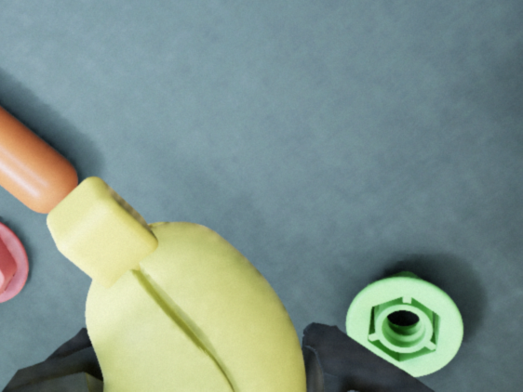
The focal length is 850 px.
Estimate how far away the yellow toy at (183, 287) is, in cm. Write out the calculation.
Physical size ≈ 2.3 cm
Edge pixels: (85, 321), (252, 265)
Apparent size = √((252 - 85)² + (321 - 265)²) = 176 px
Distance = focal length × physical size / apparent size = 850 × 2.3 / 176 = 11.1 cm
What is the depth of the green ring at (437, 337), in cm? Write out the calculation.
Physical size ≈ 3.4 cm
Edge pixels: (359, 291), (457, 351)
Apparent size = √((457 - 359)² + (351 - 291)²) = 115 px
Distance = focal length × physical size / apparent size = 850 × 3.4 / 115 = 25.1 cm
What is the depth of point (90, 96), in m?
0.276
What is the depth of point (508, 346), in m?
0.268
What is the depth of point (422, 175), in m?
0.258
